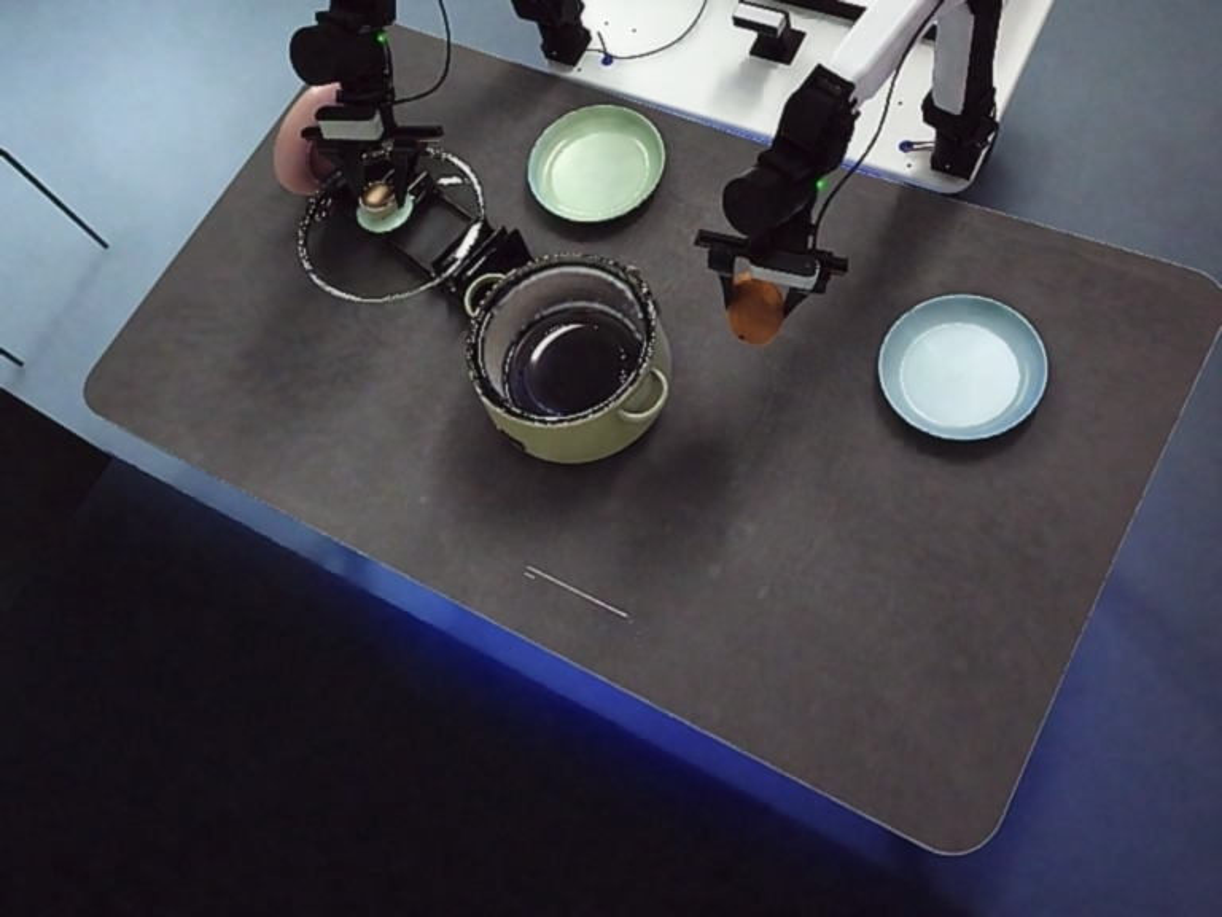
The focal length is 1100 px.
Would a 53 centimetres slot accommodate the steamer at (579,381) widthwise? Answer in JSON.
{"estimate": true}

Planning a pinch grasp: is the blue plate at (953,395) narrower than the 40 centimetres finger gap? Answer in JSON.
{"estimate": true}

What distance is the green plate at (586,175) from the camera at (cm)? Answer in JSON.
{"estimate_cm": 158}

40 centimetres of clearance, enough for the green plate at (586,175)? Answer in JSON.
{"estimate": true}

